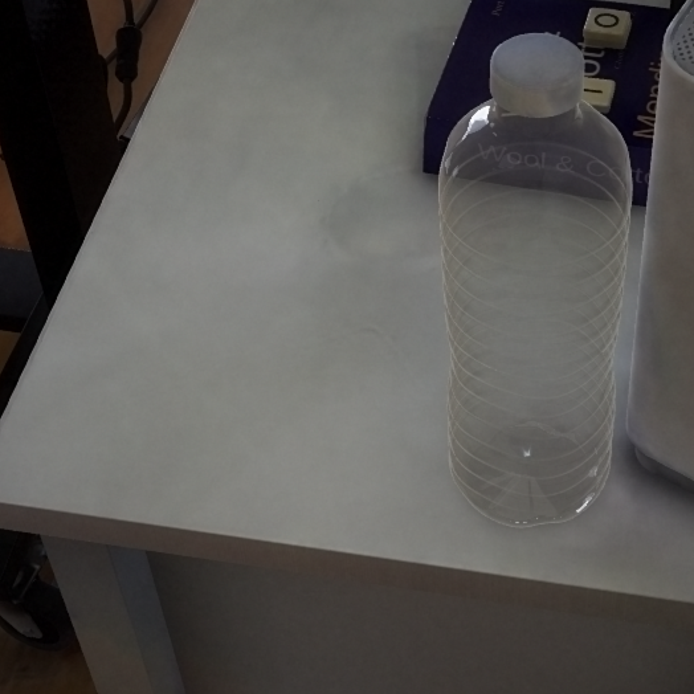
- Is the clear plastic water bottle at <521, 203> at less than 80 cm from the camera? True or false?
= True
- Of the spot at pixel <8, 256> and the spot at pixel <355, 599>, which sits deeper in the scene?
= spot at pixel <8, 256>
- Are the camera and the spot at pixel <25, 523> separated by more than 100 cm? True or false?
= False
